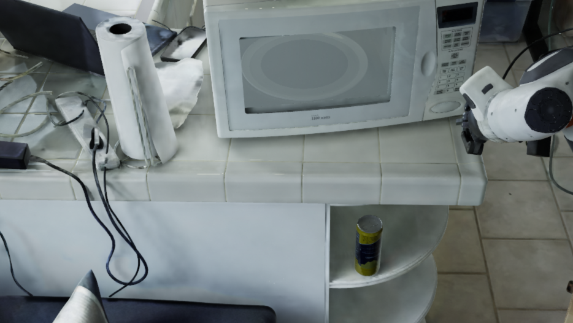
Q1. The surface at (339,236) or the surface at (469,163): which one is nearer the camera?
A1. the surface at (469,163)

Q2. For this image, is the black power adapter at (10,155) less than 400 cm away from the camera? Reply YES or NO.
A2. YES

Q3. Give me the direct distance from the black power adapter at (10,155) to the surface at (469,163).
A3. roughly 91 cm

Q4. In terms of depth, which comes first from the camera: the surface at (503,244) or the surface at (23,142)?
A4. the surface at (23,142)

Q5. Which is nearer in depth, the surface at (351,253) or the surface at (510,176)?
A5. the surface at (351,253)

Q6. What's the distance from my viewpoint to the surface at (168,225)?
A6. roughly 156 cm

